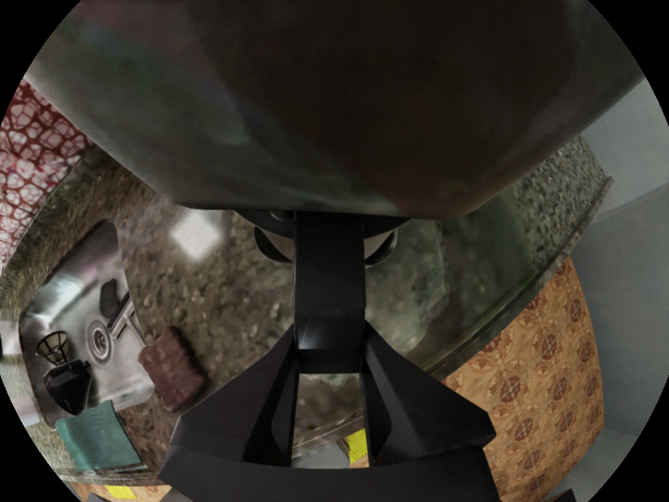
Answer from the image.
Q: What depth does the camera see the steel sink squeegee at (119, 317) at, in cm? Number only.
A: 35.4
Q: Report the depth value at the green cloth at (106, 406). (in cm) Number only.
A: 21.6
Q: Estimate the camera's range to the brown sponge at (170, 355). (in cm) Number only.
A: 23.2
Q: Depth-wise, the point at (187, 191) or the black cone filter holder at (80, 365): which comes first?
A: point at (187, 191)
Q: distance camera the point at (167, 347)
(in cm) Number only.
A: 23.4
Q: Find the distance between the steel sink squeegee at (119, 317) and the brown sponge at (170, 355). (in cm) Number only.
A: 27.3
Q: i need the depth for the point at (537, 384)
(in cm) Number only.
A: 105.8
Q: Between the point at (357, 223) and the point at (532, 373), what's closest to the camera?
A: point at (357, 223)
